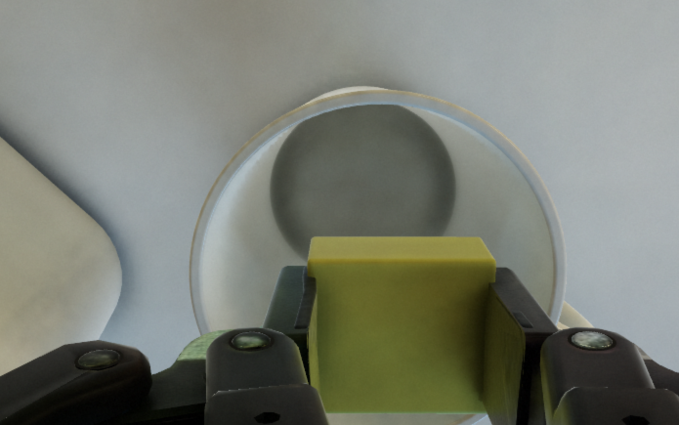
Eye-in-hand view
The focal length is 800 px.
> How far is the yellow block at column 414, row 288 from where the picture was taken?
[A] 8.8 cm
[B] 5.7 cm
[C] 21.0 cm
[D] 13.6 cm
D
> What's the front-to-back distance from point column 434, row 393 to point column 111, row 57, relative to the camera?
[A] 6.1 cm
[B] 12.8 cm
B
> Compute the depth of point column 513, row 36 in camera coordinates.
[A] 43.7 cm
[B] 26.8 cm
B
